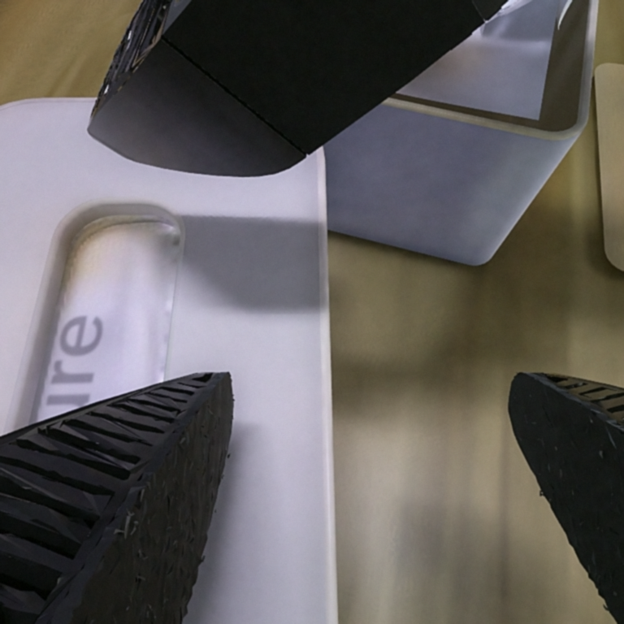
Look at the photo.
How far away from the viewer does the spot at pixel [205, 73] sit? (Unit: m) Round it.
~0.07 metres
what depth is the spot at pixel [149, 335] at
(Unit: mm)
~127 millimetres
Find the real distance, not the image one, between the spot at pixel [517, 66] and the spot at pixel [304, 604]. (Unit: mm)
~176 millimetres
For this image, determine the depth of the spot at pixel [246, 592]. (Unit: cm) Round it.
~10 centimetres
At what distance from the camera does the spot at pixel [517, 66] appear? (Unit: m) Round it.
~0.17 metres
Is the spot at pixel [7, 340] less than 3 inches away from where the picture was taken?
no
